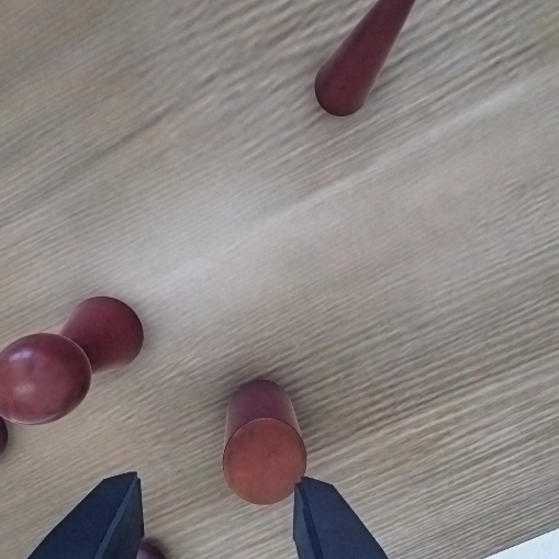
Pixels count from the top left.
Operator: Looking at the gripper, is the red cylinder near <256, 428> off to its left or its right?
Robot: right
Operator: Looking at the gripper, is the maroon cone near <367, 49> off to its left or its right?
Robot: right
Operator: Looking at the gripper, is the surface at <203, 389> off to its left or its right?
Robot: left
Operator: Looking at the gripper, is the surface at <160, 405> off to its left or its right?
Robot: left
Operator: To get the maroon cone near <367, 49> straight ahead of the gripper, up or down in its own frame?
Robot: up
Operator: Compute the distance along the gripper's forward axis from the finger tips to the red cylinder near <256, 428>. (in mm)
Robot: 29
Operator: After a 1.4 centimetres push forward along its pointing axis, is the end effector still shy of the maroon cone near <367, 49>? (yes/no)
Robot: yes
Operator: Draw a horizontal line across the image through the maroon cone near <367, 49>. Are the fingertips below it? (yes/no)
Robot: yes
